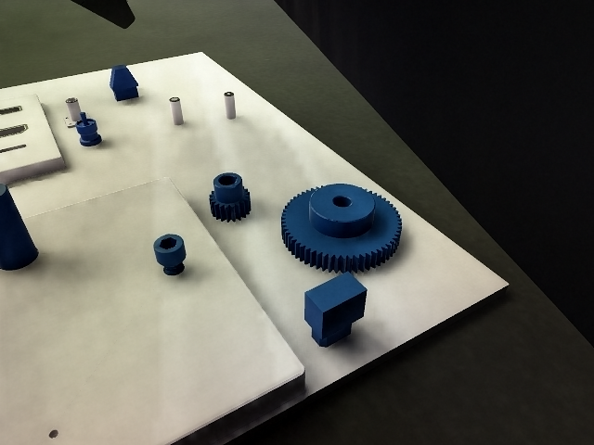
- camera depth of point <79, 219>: 23 centimetres.
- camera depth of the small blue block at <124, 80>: 37 centimetres.
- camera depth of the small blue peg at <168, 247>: 20 centimetres.
